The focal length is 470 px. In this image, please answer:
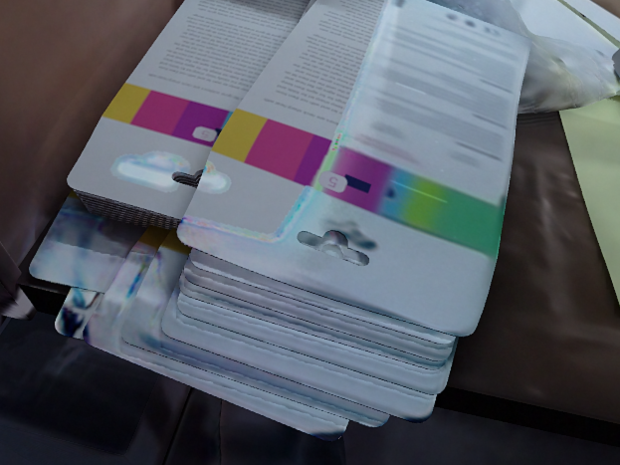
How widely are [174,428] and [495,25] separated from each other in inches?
24.68

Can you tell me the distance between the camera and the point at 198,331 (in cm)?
19.8

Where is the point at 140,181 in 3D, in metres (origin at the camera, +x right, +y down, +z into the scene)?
(-0.081, -0.024, 0.228)

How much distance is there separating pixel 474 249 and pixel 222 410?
0.541 m

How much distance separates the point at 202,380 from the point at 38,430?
39.8 centimetres

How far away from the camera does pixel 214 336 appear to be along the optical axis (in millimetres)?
198

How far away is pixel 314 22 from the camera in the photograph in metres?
0.305

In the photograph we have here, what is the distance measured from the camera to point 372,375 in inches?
7.63

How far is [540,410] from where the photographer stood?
0.213 meters

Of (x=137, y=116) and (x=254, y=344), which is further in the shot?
(x=137, y=116)

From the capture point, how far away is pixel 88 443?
18.92 inches

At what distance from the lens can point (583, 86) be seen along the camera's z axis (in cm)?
34.6

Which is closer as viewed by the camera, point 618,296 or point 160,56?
point 618,296

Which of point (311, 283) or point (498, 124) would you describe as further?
point (498, 124)

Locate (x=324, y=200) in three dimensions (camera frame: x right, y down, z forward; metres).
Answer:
(0.007, -0.015, 0.226)

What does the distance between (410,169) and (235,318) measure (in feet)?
0.388

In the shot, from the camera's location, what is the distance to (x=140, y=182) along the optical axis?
228 millimetres

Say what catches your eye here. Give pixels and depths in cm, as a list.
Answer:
- header cards [342,131]: 25.3 cm
